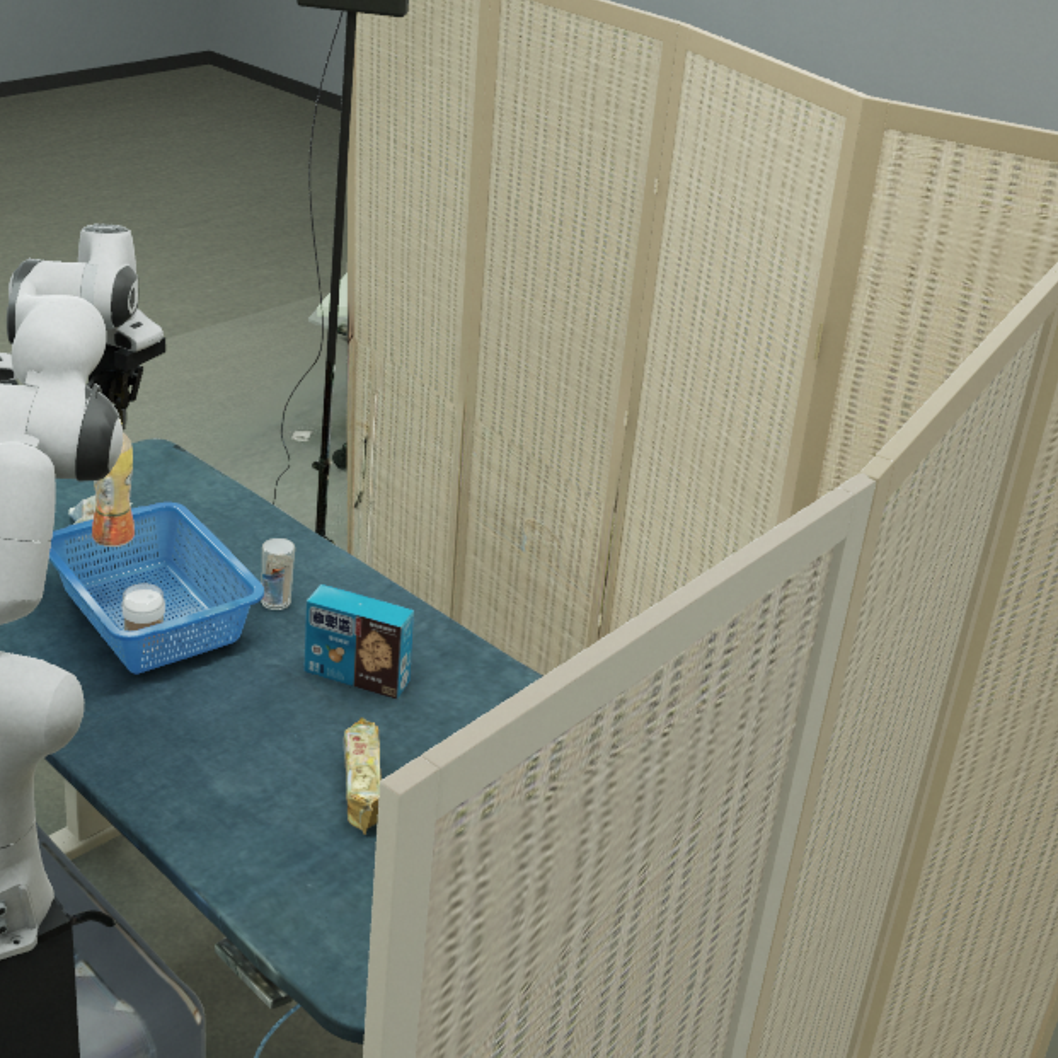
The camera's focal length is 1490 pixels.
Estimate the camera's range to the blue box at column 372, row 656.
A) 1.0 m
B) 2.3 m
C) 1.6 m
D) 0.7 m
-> B
